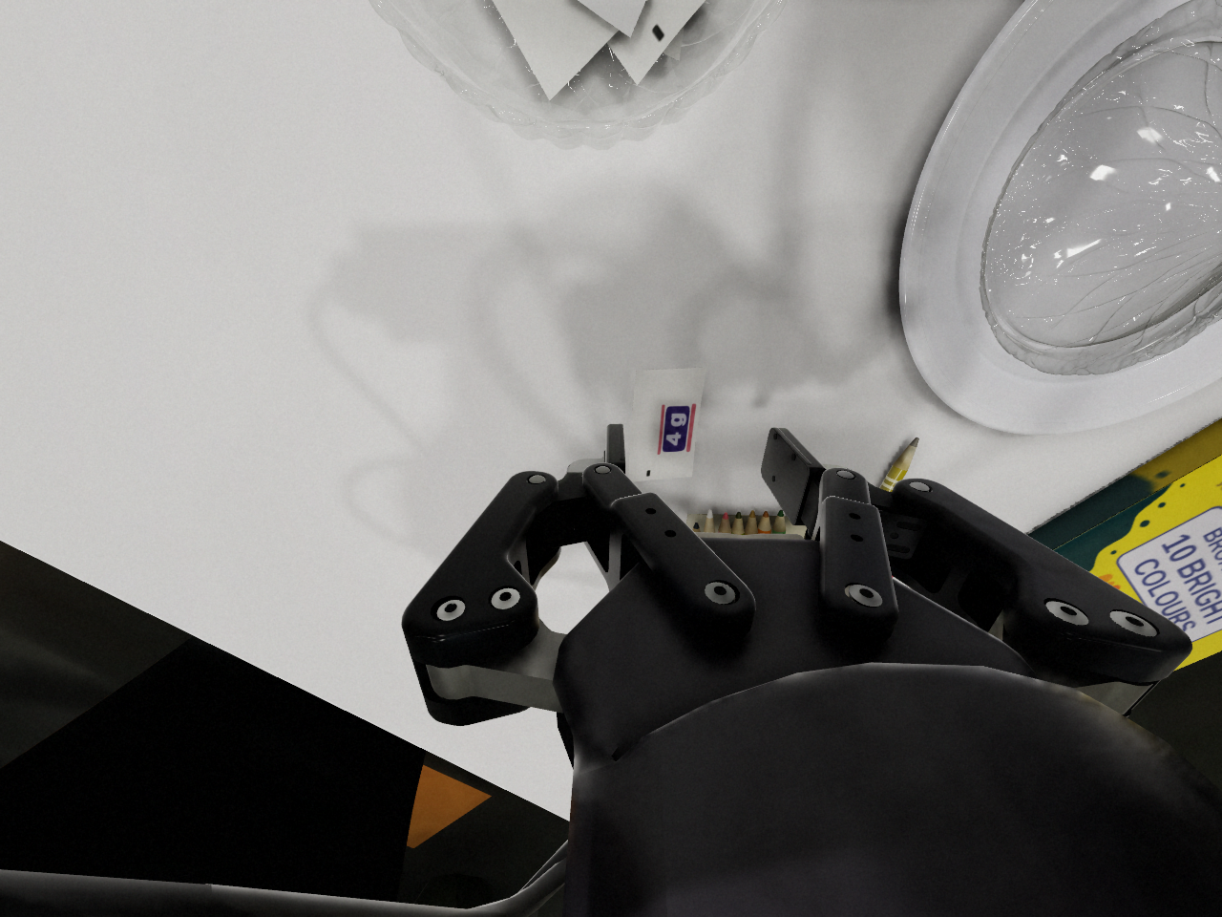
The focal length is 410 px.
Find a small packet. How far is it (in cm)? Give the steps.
Pixel: (655, 451)
Endpoints: (661, 479), (671, 368)
Span in the image = sqrt((671 - 661)^2 + (479 - 368)^2) = 111 px
Actual span ≈ 5.9 cm
Depth = focal length * actual span / span in the image = 410 * 5.9 / 111 = 21.8 cm
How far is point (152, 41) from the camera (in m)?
0.144
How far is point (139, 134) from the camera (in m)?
0.156
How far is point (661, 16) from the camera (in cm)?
12.5
